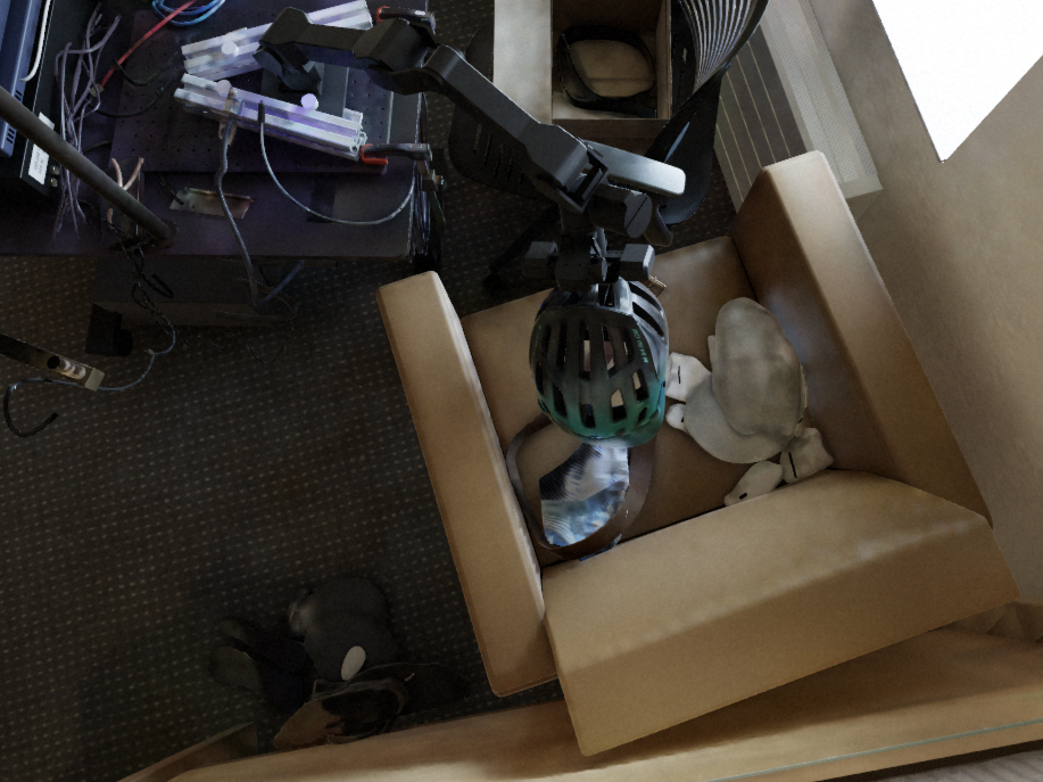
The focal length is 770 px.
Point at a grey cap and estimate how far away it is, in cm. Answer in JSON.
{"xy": [733, 421], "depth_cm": 132.9}
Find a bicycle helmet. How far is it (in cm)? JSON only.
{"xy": [628, 317], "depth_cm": 111.7}
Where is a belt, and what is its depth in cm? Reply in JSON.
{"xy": [588, 544], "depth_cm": 124.9}
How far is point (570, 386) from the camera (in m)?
1.165
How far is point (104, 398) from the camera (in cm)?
195.8
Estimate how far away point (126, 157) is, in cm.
125.6
